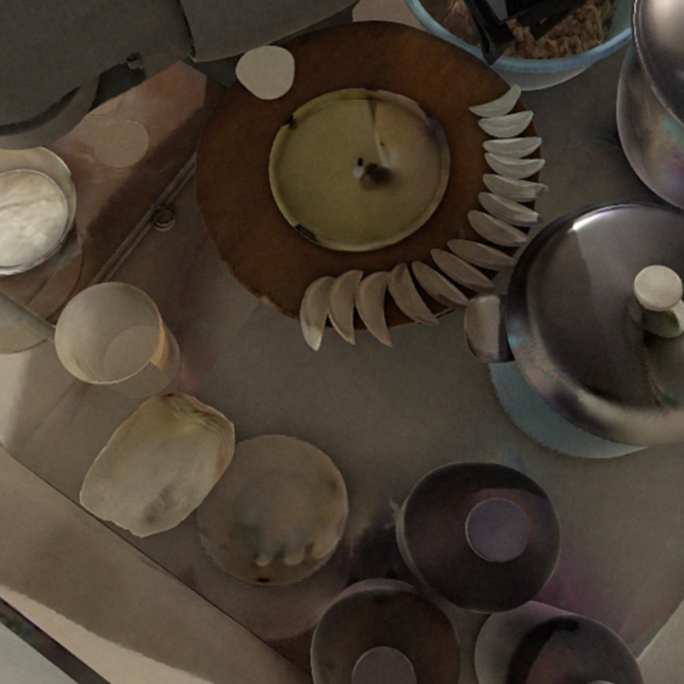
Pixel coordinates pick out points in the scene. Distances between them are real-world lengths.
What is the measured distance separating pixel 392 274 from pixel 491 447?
256 mm

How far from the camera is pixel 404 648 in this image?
0.527m

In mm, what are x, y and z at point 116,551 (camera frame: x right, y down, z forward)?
(-241, 225, 759)

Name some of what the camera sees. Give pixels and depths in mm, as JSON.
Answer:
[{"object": "translucent container", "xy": [97, 330], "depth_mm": 868}, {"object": "yellowish lid", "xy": [353, 148], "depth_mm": 814}, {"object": "beige dish", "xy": [268, 479], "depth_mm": 848}, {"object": "raw dumpling", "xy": [497, 108], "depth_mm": 805}, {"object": "dark bottle", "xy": [392, 647], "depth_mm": 524}, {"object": "flour bowl", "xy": [59, 174], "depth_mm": 933}]

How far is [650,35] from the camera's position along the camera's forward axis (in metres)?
0.724

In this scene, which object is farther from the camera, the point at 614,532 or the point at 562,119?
the point at 562,119

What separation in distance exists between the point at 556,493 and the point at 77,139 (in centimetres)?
78.3

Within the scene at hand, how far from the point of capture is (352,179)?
2.631 ft

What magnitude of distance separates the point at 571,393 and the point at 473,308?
130 mm

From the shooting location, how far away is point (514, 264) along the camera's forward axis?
0.762m

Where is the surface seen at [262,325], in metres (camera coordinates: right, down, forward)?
(-0.101, -0.021, 0.908)

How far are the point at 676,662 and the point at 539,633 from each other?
140mm

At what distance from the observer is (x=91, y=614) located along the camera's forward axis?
522 millimetres

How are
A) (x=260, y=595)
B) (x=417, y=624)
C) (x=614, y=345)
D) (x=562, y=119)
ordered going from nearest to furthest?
(x=417, y=624), (x=614, y=345), (x=260, y=595), (x=562, y=119)

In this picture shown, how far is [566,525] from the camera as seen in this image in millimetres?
822

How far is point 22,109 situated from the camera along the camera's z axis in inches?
16.90

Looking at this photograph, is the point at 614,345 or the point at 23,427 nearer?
the point at 614,345

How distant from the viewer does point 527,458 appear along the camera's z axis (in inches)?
33.28
